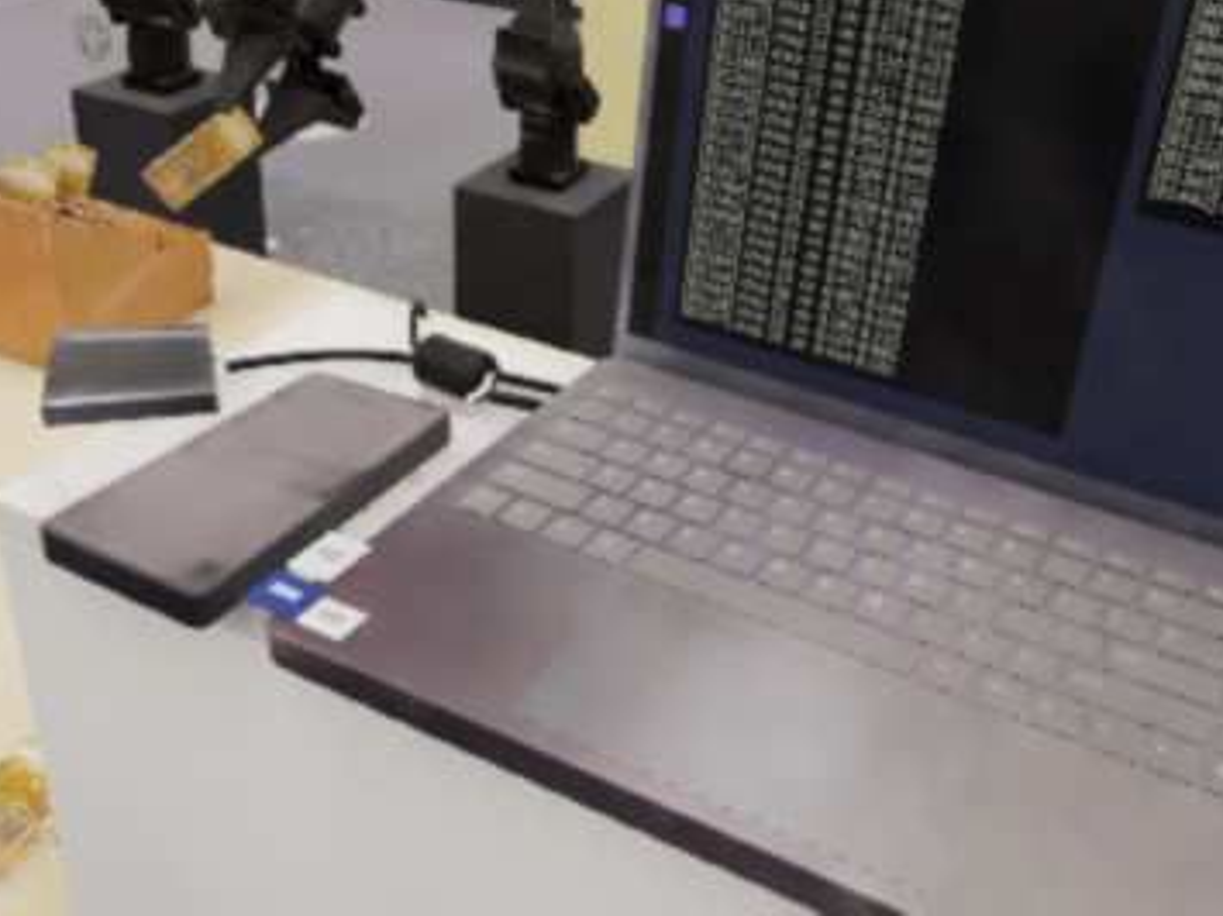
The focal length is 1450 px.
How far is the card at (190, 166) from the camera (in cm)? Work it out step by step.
Real size ≈ 8.4 cm
Endpoints: (158, 192), (249, 120)
Size in pixels = √((249 − 158)² + (192 − 120)²) = 116 px
Depth = focal length × real size / size in pixels = 1450 × 8.4 / 116 = 105.0 cm
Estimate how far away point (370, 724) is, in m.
0.480
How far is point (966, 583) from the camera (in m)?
0.492
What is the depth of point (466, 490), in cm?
52.1
